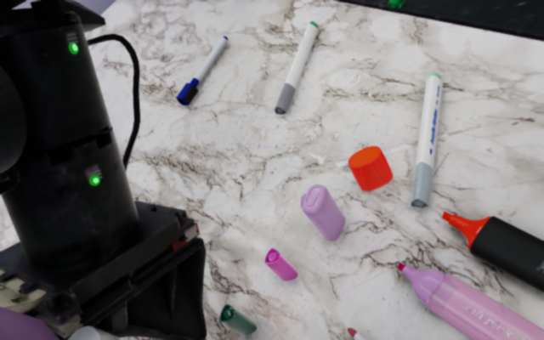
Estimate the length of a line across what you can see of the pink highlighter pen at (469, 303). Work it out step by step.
True size ≈ 2.6 cm
Opposite edges: (455, 328), (478, 289)
Apparent size = √((478 − 455)² + (328 − 289)²) = 45 px
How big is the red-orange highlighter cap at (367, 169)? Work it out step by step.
True size ≈ 2.6 cm
Opposite edges: (354, 176), (386, 160)
Apparent size = √((386 − 354)² + (176 − 160)²) = 36 px
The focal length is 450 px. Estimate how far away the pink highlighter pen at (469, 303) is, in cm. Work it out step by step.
Distance = focal length × true size / apparent size = 450 × 2.6 / 45 = 26.0 cm
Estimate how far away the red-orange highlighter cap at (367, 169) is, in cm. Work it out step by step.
Distance = focal length × true size / apparent size = 450 × 2.6 / 36 = 32.5 cm
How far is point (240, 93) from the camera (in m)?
0.491
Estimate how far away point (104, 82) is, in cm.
65.4
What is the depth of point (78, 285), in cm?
19.6
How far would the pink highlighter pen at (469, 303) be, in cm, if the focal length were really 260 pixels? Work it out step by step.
Distance = focal length × true size / apparent size = 260 × 2.6 / 45 = 15.0 cm
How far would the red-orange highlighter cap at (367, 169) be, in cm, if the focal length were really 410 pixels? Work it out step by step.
Distance = focal length × true size / apparent size = 410 × 2.6 / 36 = 29.6 cm
